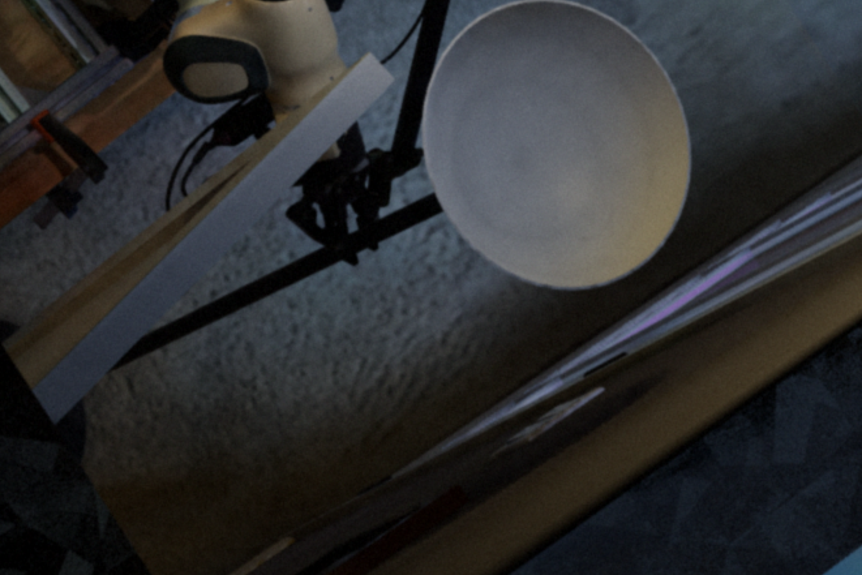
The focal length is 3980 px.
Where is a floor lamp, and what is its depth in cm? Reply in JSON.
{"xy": [543, 112], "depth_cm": 387.0}
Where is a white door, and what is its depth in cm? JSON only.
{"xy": [63, 340], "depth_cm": 373.7}
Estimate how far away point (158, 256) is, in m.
3.44
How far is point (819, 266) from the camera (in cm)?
408.4
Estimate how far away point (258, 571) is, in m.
5.31
